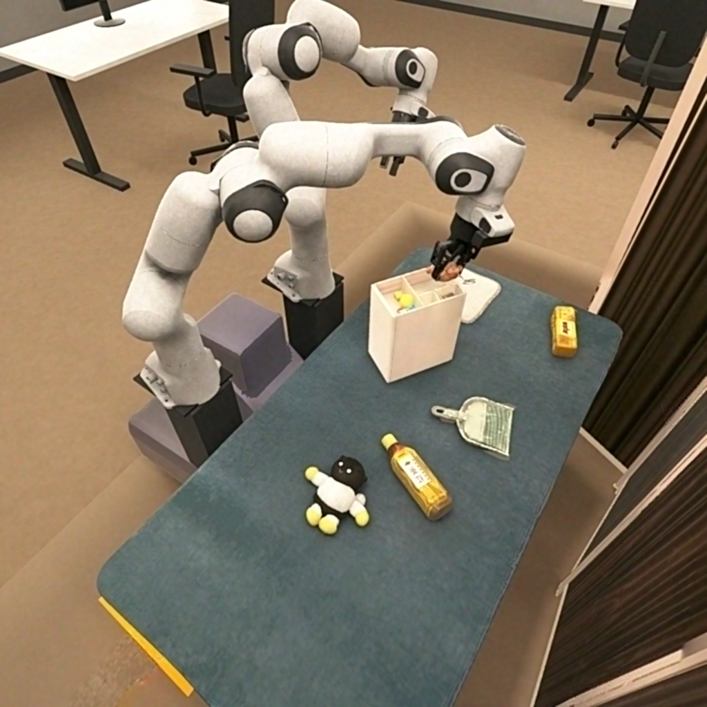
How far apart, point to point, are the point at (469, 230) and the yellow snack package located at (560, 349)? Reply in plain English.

Looks like 53.3 cm.

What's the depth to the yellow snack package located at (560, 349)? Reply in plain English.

140.7 cm or so.

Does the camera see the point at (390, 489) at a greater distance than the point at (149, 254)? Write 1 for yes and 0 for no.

1

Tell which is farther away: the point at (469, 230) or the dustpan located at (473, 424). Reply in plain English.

The dustpan located at (473, 424) is further away.

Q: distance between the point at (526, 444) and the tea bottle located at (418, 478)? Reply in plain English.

Around 31.1 cm, point to point.

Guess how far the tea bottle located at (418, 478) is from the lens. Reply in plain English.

Looks like 111.8 cm.

